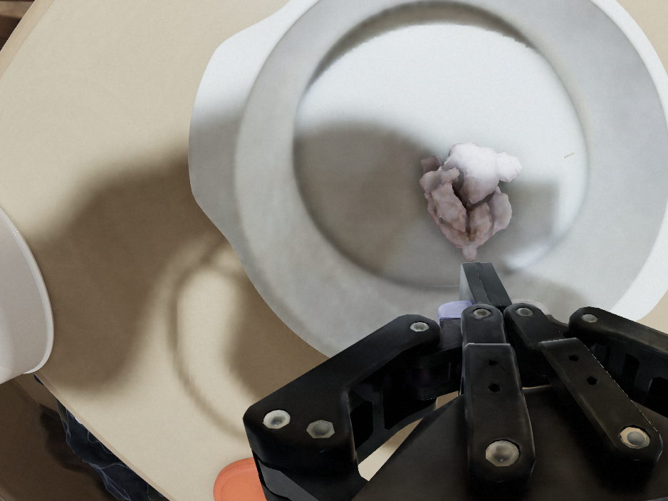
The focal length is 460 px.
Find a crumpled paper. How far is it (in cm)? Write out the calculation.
Location: (473, 199)
Edge pixels: (435, 222), (507, 153)
Apparent size = sqrt((507 - 435)**2 + (222 - 153)**2) = 100 px
Real size ~ 5.6 cm
Distance = focal length * real size / apparent size = 460 * 5.6 / 100 = 25.8 cm
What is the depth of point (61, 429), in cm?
87.4
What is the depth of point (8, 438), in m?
0.719
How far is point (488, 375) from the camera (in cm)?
9.1
